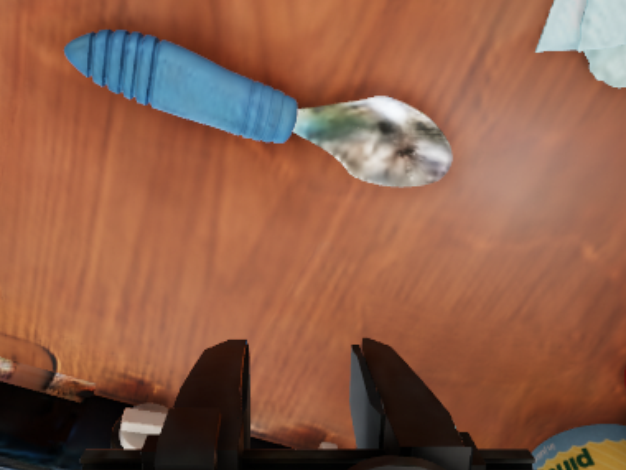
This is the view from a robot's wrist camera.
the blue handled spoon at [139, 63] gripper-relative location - 5.2 cm left / 9.0 cm up / 3.8 cm forward.
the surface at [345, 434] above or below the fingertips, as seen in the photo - Below.
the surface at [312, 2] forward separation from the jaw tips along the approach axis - 4.0 cm.
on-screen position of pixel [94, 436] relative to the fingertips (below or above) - Below.
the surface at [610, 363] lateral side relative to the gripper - Right.
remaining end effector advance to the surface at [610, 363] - 6.2 cm.
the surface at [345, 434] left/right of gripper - Right.
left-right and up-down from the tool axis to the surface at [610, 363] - 14.1 cm right / 3.5 cm down.
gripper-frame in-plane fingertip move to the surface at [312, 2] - 0.4 cm right / 10.9 cm up.
